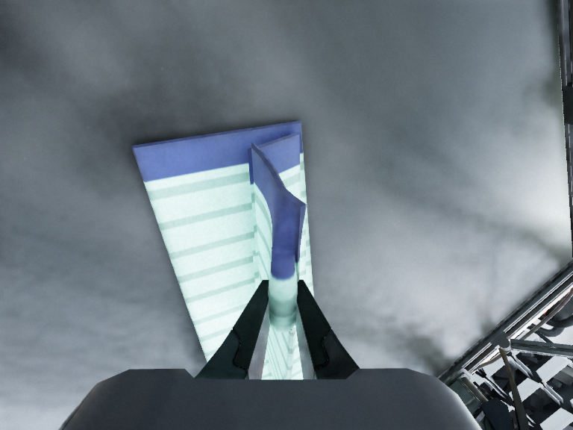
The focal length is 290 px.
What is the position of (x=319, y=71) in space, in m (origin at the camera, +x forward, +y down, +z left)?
(0.205, -0.103, -0.024)

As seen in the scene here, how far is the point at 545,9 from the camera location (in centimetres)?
25.3

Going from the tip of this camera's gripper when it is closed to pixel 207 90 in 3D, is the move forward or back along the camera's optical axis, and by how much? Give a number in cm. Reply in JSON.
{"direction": "forward", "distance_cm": 4.0}

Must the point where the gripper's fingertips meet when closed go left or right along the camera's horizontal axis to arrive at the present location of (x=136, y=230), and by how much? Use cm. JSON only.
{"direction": "left", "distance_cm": 10.9}

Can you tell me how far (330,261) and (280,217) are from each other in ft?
0.638

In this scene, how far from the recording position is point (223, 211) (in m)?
0.226

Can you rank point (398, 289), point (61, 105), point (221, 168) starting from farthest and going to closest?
point (398, 289) > point (221, 168) > point (61, 105)

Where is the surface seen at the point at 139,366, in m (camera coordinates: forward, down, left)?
(0.282, 0.149, 0.145)

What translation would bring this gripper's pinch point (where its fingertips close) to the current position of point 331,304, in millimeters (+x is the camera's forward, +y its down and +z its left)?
(207, 73, -57)

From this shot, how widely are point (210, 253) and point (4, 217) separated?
131 mm

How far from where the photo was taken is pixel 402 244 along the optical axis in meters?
0.344

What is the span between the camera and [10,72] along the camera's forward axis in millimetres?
147

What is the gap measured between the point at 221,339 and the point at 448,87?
32.5cm

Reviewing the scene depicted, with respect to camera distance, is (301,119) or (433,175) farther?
(433,175)

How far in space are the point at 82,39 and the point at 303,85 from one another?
131 mm

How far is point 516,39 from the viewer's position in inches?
10.11

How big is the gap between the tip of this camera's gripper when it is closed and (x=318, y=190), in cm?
13.1

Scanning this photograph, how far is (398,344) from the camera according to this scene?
47.6cm

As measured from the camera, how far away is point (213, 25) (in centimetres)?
16.9

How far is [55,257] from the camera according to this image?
0.658ft

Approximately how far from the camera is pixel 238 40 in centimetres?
17.7

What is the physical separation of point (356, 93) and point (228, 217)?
0.460ft

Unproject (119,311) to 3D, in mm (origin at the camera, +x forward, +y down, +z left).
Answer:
(242, 81, 141)

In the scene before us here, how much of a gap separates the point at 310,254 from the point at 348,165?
95 mm

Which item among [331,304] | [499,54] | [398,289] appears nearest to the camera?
[499,54]

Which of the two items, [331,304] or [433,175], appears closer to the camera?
[433,175]

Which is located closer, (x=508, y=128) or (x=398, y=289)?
(x=508, y=128)
